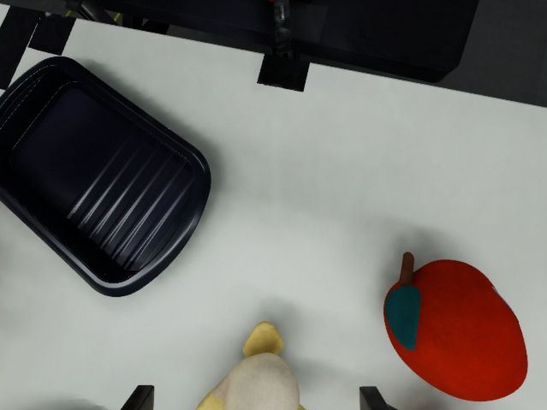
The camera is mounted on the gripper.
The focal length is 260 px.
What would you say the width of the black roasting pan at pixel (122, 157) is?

Something like 15.2 cm.

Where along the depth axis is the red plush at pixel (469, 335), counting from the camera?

14.6 cm, roughly.

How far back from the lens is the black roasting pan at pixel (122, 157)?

Approximately 27.6 cm.

